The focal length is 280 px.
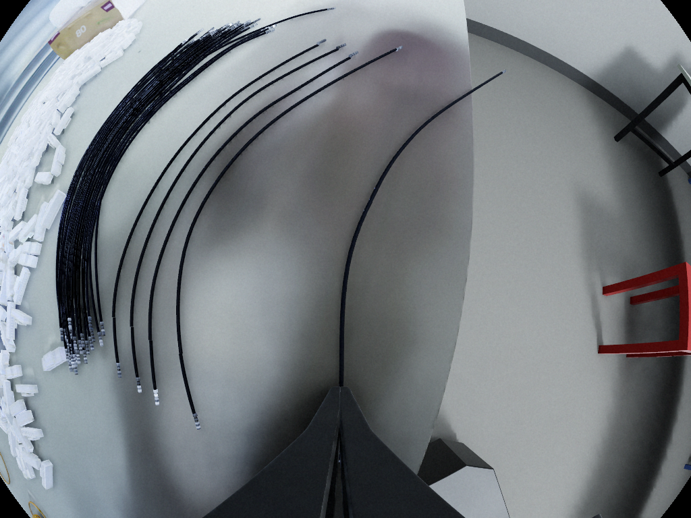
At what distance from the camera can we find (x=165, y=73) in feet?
0.485

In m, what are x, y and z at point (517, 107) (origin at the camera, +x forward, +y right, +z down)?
(1.088, 0.869, -0.763)

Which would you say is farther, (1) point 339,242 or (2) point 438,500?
(1) point 339,242

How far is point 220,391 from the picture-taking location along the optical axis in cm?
10.2

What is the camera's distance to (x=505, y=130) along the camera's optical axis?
1.039 m

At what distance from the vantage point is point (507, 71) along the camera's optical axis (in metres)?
1.169

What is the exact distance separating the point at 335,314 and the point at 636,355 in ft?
4.907

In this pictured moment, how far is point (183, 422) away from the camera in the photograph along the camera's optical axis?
0.097 m

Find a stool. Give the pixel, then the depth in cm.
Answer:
[654, 277], 56.8 cm

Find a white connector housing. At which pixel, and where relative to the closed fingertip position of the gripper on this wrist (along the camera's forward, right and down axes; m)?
(54, 361), offset (-0.007, -0.168, 0.007)

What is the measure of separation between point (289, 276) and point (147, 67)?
22.7cm

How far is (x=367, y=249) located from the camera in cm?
11.8

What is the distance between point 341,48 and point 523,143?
4.103 ft

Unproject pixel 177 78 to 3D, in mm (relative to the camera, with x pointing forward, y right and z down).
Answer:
(146, -120, -129)

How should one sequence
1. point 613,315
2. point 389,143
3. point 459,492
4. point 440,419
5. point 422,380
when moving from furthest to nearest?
point 613,315, point 440,419, point 459,492, point 389,143, point 422,380

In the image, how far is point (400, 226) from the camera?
0.395ft

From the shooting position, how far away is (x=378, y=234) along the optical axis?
0.392ft

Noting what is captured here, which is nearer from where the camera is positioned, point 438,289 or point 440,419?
point 438,289

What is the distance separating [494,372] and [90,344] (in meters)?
0.988
